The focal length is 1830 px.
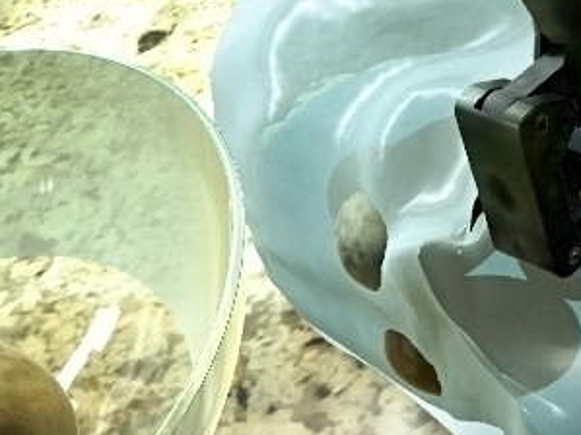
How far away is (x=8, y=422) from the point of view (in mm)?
645

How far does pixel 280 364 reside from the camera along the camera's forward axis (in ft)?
2.26

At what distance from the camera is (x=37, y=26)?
907 millimetres

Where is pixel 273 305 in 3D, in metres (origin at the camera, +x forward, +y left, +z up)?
(0.713, 0.007, -0.035)

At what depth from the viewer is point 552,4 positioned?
0.51m

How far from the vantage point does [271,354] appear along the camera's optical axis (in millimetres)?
695

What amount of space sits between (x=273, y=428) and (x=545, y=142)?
203mm

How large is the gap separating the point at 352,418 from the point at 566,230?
6.32 inches

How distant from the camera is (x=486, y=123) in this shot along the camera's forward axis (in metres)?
0.51

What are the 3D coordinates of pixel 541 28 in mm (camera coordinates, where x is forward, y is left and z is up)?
(519, -71, 54)

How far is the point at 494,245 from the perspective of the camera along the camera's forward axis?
54.7cm

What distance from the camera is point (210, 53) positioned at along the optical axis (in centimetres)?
84.4

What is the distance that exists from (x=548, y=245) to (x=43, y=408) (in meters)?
0.21

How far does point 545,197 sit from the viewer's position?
20.26 inches

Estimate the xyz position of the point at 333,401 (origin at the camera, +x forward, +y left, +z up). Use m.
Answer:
(0.667, -0.016, -0.067)
